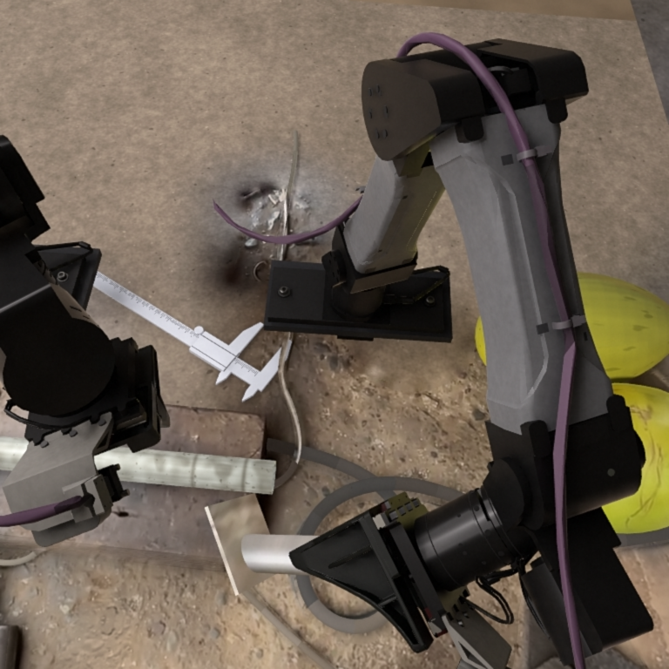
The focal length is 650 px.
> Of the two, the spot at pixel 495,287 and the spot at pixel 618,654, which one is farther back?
The spot at pixel 618,654
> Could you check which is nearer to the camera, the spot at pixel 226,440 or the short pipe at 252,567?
The short pipe at 252,567
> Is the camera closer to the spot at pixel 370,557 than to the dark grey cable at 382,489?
Yes
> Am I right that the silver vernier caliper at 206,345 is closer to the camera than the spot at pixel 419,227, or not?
No
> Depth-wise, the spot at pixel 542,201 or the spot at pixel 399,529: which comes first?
The spot at pixel 542,201
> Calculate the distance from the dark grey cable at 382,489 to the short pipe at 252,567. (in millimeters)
Approximately 221 mm
